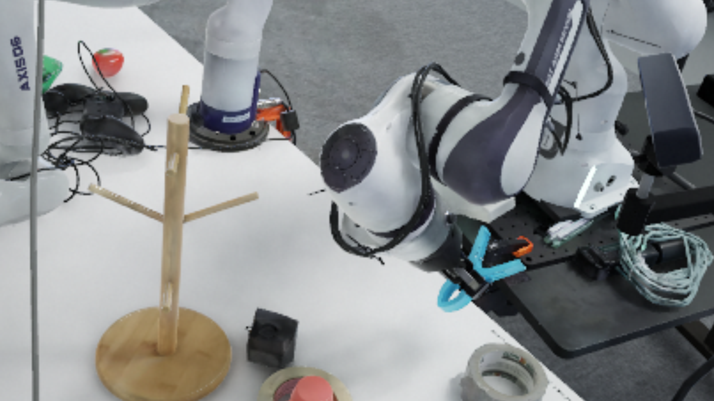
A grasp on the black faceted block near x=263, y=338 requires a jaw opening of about 6.1 cm.
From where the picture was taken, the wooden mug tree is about 103.8 cm away.
